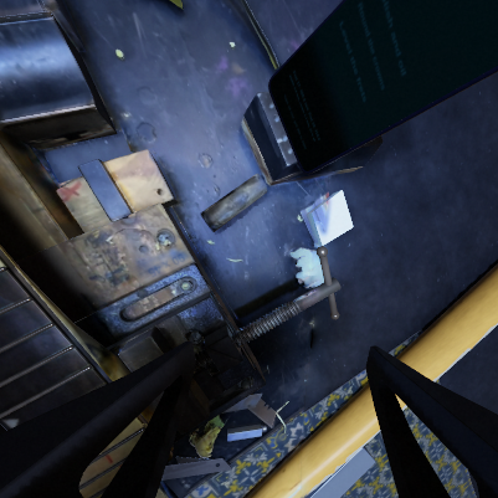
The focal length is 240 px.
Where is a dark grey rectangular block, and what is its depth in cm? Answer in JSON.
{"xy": [227, 203], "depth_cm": 21.1}
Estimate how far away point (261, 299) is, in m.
0.27
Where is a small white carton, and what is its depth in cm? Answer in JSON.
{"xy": [324, 221], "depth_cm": 26.1}
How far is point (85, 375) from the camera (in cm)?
14.3
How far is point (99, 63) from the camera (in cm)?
19.8
